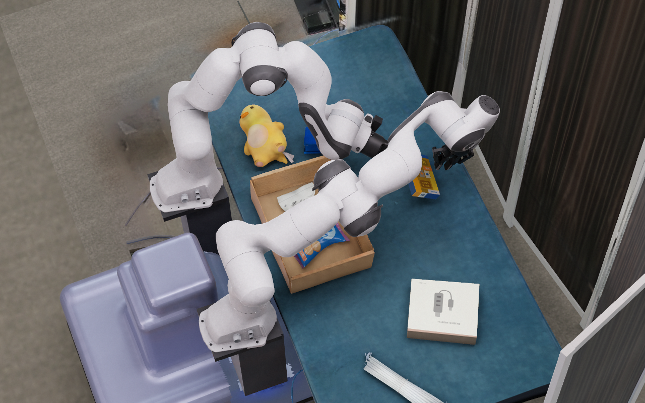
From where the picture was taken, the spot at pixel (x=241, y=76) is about 3.61 m away.
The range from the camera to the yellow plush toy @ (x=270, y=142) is 4.03 m.
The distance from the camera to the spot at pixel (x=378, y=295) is 3.87 m.
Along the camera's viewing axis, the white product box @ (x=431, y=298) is 3.80 m out.
